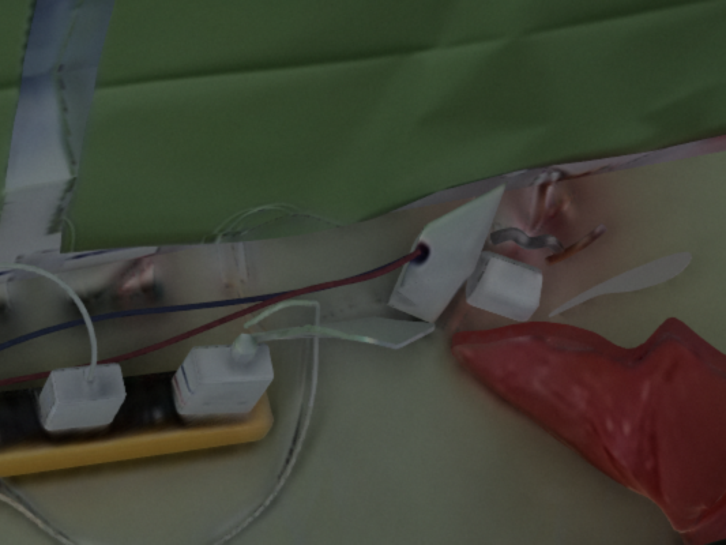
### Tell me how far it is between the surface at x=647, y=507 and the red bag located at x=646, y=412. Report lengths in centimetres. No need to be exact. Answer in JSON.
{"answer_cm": 8}

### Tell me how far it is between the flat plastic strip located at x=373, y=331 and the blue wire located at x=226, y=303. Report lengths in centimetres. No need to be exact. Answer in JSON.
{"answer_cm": 9}

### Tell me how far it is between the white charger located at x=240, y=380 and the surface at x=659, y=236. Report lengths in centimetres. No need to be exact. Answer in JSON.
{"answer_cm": 35}

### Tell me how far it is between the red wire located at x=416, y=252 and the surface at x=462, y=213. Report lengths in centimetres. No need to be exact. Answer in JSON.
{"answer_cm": 4}

